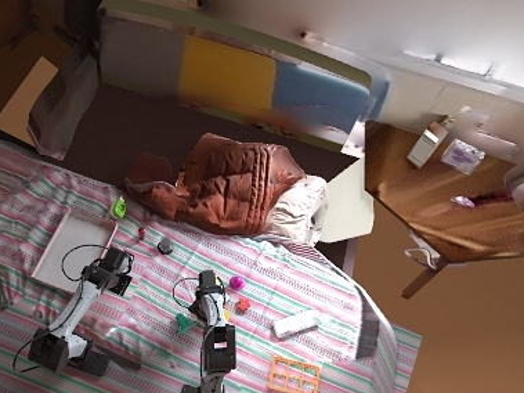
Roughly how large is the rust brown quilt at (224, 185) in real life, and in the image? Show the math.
Real size ≈ 40.8 cm
Endpoints: (178, 177), (280, 196)
Size in the image = sqrt((280 - 178)^2 + (196 - 177)^2) = 104 px
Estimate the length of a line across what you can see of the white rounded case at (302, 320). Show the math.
Real size ≈ 17.3 cm
Endpoints: (275, 330), (319, 315)
Size in the image = sqrt((319 - 275)^2 + (330 - 315)^2) = 46 px
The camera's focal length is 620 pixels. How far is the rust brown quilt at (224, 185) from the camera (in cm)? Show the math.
Depth = focal length * real size / size in the image = 620 * 40.8 / 104 = 243.2 cm
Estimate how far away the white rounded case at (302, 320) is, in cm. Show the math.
Depth = focal length * real size / size in the image = 620 * 17.3 / 46 = 233.2 cm
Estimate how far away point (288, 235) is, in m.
2.414
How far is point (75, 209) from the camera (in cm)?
231.6
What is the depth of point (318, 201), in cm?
250.3
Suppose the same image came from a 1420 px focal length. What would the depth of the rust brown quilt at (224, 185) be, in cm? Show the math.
Depth = focal length * real size / size in the image = 1420 * 40.8 / 104 = 557.1 cm
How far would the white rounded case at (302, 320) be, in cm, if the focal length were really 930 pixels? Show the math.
Depth = focal length * real size / size in the image = 930 * 17.3 / 46 = 349.8 cm
